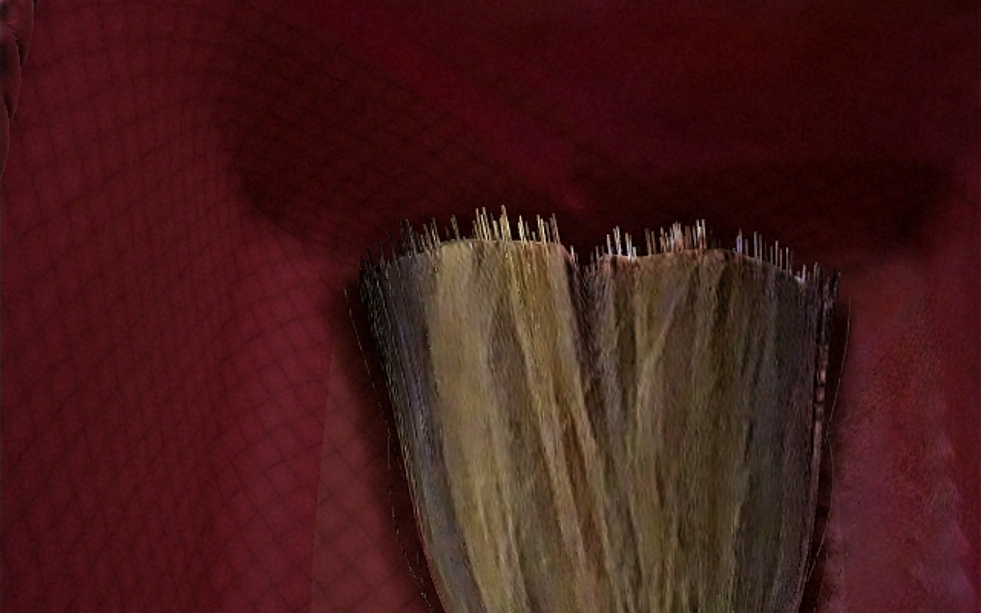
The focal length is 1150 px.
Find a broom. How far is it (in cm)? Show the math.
Position in the image: (655, 439)
Edges: (392, 409), (833, 409)
Size in pixels = 833 - 392 = 441 px
True size ≈ 14.0 cm
Distance from the camera = focal length * true size / size in pixels = 1150 * 14.0 / 441 = 36.5 cm
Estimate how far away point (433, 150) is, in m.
0.37
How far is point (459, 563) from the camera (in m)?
0.34
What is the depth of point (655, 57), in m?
0.33
